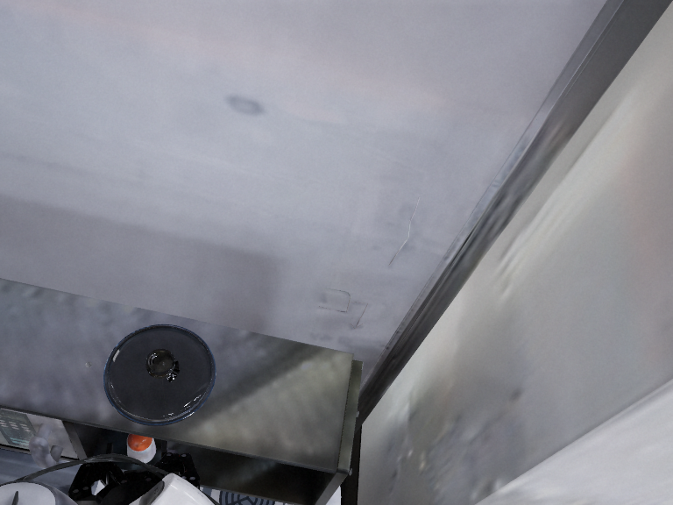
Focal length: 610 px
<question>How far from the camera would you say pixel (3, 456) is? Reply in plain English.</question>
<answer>The depth of pixel (3, 456) is 0.949m.</answer>
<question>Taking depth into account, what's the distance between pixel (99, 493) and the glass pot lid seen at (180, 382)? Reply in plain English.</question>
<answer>The straight-line distance between pixel (99, 493) and the glass pot lid seen at (180, 382) is 0.147m.</answer>
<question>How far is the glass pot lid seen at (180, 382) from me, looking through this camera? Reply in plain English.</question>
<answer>The distance between the lens and the glass pot lid seen at (180, 382) is 0.678m.</answer>
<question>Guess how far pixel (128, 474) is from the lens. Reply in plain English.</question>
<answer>Along the camera's viewing axis, pixel (128, 474) is 0.700m out.</answer>
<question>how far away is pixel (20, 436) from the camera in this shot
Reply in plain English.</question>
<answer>The z-distance from the camera to pixel (20, 436) is 0.730m.</answer>
